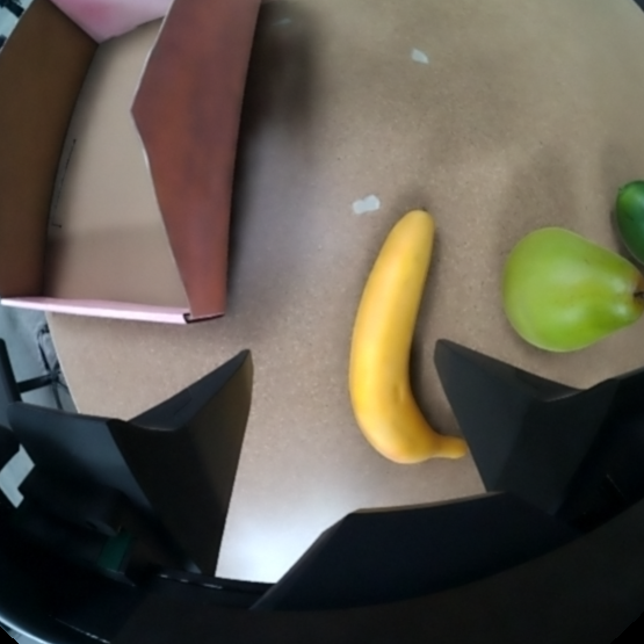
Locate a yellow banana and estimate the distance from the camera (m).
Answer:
(382, 397), 0.157 m

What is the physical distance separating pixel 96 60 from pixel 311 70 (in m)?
0.256

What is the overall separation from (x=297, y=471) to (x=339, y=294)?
0.128 m

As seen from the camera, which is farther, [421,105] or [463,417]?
[421,105]

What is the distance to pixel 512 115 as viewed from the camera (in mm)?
169

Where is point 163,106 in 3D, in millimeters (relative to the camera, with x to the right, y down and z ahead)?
(-65, -86, 95)

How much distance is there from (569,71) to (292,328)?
0.337m

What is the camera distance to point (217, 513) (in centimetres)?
6.5

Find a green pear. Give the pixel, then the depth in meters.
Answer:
(547, 289), 0.129 meters

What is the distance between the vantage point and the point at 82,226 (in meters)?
0.205

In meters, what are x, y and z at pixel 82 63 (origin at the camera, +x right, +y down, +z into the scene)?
(-0.257, -0.270, 0.181)

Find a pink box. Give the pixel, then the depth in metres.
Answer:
[139, 63], 0.187 metres

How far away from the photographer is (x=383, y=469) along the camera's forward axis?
7.92 inches

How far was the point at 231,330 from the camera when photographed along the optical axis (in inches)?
7.96

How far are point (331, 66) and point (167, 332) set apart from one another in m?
0.232

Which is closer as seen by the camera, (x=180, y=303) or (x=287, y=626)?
(x=287, y=626)

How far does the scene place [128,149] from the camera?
0.641 feet

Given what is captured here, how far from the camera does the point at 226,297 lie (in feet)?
0.657

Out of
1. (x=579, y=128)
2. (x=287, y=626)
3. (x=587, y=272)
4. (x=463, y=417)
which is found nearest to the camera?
(x=287, y=626)

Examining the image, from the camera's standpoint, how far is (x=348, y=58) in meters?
0.176
